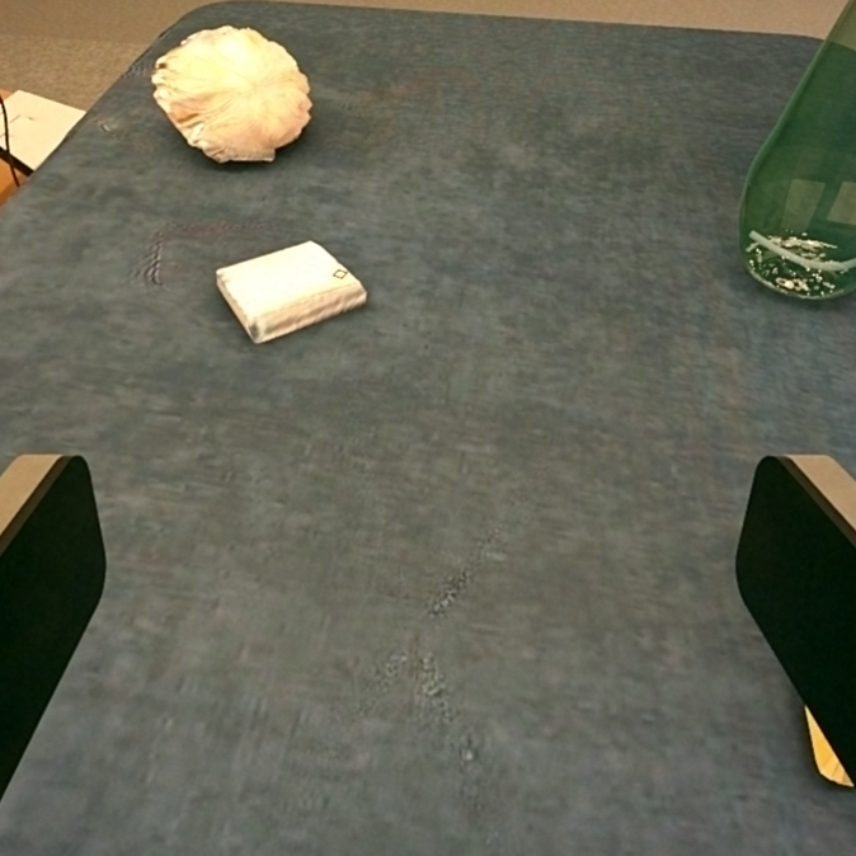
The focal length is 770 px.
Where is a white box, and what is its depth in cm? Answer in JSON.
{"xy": [273, 296], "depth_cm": 45.7}
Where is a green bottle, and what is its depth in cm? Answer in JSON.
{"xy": [799, 201], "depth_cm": 43.2}
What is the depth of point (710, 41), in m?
0.781
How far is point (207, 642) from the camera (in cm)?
32.5
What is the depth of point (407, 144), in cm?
62.9
